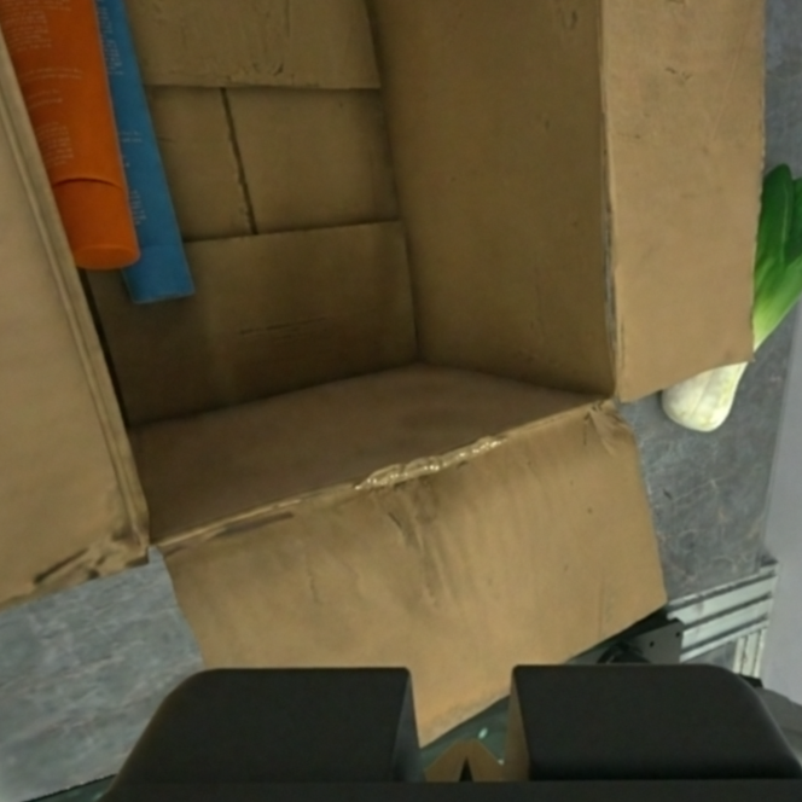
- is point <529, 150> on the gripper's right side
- yes
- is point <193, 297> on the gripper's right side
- no
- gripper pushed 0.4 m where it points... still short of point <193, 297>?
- no
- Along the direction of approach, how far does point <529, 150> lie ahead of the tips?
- 17.2 cm
